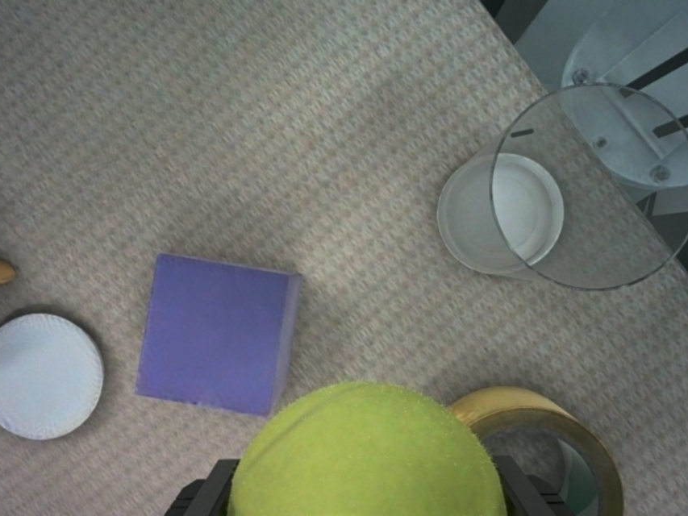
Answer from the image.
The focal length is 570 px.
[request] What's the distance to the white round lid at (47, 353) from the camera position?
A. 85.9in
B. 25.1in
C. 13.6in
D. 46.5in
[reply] C
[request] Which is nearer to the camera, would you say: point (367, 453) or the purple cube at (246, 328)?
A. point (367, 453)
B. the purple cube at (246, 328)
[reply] A
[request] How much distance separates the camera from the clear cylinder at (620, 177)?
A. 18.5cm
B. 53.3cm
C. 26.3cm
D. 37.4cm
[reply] C
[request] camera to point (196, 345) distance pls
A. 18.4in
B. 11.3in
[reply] B
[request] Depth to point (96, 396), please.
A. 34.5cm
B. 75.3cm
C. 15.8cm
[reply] A
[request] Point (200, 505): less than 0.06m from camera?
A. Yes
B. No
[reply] B
